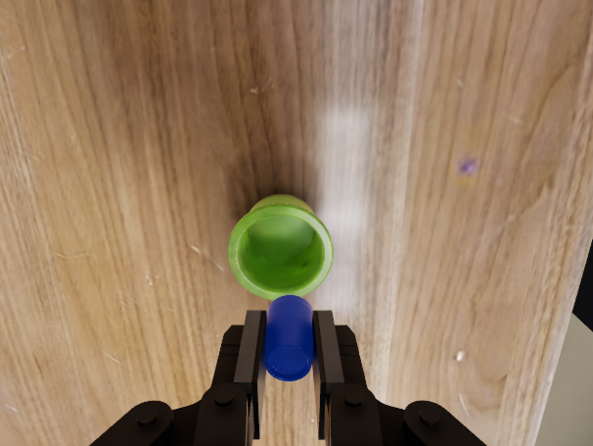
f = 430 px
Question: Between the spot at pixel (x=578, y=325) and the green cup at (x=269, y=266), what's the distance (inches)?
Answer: Roughly 55.9 in.

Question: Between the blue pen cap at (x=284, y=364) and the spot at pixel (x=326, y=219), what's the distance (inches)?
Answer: Roughly 4.3 in.

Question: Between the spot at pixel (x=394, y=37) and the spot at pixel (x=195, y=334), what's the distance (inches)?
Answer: Roughly 8.0 in.

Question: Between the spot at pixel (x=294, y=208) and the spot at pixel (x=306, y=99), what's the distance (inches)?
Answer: Roughly 2.3 in.

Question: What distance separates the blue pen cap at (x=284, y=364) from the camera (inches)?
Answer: Roughly 5.7 in.

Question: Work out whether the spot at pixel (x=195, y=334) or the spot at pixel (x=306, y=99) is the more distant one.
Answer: The spot at pixel (x=195, y=334).

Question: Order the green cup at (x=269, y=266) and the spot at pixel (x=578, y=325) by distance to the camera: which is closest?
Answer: The green cup at (x=269, y=266).

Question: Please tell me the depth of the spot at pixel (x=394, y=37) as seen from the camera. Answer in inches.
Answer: Roughly 8.1 in.

